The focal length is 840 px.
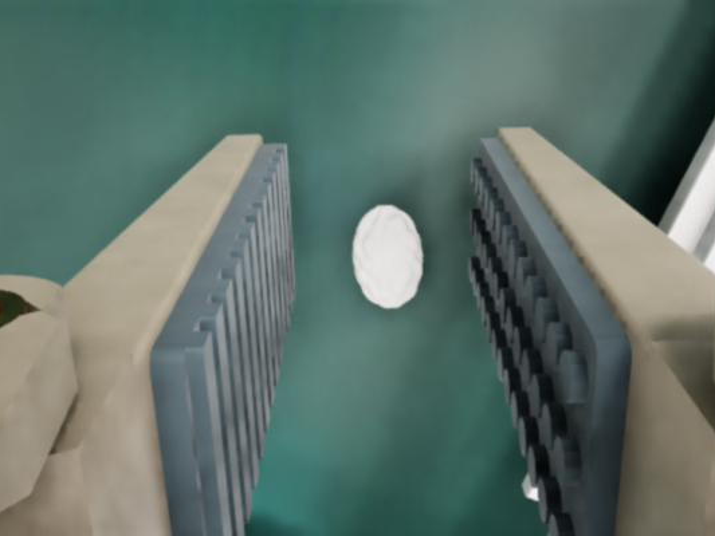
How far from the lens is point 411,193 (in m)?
0.11

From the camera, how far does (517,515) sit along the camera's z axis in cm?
12.6

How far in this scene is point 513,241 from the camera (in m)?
0.07

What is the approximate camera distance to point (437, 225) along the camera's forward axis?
0.370 ft

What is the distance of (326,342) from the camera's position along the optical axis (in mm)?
118

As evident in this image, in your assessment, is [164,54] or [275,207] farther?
[164,54]

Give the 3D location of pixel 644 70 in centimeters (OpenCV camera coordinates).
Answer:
(3.7, -2.5, 10.7)

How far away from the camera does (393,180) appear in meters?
0.11

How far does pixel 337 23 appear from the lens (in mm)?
105

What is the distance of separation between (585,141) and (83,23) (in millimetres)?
66

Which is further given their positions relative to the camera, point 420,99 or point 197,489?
point 420,99

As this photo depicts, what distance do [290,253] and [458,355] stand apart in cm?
3.2

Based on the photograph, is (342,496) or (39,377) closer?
(39,377)

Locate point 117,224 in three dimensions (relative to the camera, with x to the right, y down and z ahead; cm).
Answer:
(-3.2, -0.6, 11.3)

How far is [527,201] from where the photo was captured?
0.239 ft

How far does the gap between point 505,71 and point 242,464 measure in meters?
0.07
